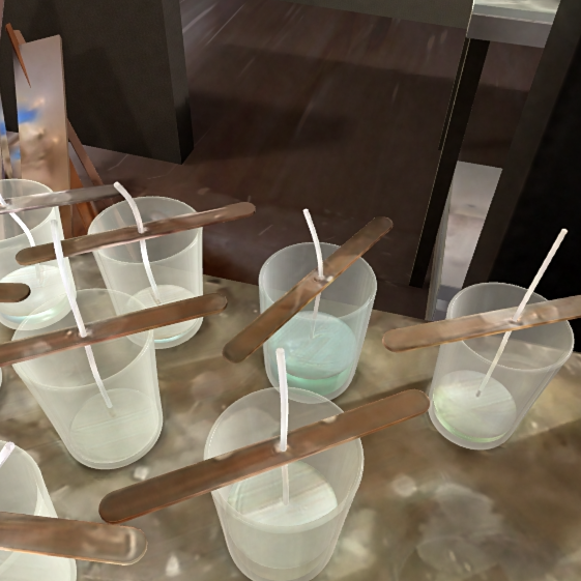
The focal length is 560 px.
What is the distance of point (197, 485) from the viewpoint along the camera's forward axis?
18.6cm

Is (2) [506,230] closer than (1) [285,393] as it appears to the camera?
No

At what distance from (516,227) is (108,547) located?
43.9 centimetres

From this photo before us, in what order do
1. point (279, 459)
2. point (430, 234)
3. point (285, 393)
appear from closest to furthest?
point (285, 393) → point (279, 459) → point (430, 234)

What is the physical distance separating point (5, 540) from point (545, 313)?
0.223m

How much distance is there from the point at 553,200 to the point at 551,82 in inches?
3.74

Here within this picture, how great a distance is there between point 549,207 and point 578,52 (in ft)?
0.411

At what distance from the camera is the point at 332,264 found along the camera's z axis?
0.268 metres

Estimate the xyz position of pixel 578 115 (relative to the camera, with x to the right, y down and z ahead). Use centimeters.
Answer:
(21.4, -13.0, 41.9)

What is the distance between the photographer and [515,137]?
0.584 m

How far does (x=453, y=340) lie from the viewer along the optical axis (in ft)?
0.771

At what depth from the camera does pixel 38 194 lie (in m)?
0.299

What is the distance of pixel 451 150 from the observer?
1342 mm

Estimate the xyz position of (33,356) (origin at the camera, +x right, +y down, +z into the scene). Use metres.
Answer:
(-0.101, 0.026, 0.222)

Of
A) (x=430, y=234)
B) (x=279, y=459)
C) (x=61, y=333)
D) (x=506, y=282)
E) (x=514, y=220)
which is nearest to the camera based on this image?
(x=279, y=459)

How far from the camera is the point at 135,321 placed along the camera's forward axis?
0.775ft

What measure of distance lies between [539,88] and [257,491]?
45.0cm

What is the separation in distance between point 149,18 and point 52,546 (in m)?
1.815

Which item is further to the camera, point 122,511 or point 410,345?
point 410,345

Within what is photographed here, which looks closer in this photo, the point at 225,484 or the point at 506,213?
the point at 225,484

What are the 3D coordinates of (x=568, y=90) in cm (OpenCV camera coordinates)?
(20.4, -14.7, 41.5)

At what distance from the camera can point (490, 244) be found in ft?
1.930

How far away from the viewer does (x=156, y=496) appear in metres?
0.183
